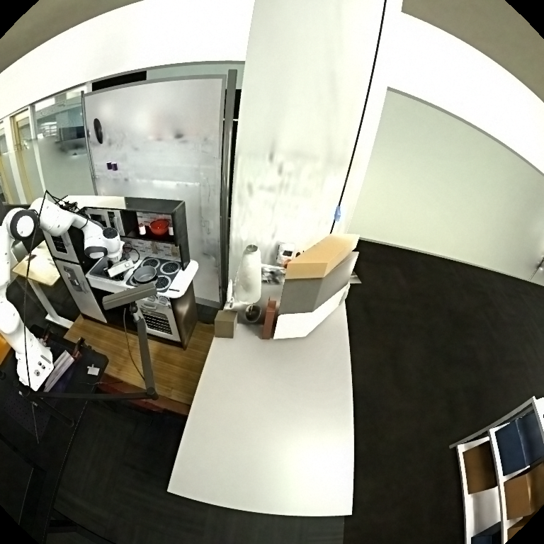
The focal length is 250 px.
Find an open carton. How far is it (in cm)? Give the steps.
Position in the image: (327, 254)
Edges: (314, 245), (331, 270)
Span in the image = √((331 - 314)² + (270 - 245)²) = 30 px
True span ≈ 8.4 cm
Distance from the camera = focal length × true span / span in the image = 250 × 8.4 / 30 = 70.0 cm
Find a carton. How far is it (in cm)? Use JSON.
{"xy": [290, 321], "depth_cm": 73.6}
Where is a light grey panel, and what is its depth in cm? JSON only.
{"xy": [84, 299], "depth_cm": 130.7}
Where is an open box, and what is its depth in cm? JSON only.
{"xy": [304, 292], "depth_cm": 68.1}
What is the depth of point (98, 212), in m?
1.055
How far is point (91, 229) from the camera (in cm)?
89.0
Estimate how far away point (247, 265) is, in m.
0.818
